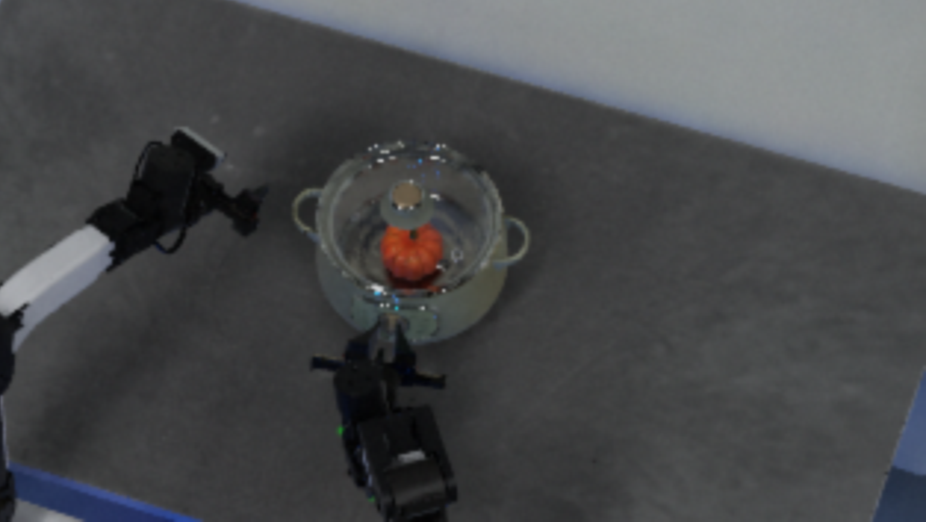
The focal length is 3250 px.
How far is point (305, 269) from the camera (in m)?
4.307
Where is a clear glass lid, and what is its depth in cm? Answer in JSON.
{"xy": [405, 190], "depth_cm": 414.2}
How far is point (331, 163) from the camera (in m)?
4.404
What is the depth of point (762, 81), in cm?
424.5
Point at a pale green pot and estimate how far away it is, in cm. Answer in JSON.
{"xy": [411, 317], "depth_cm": 413.4}
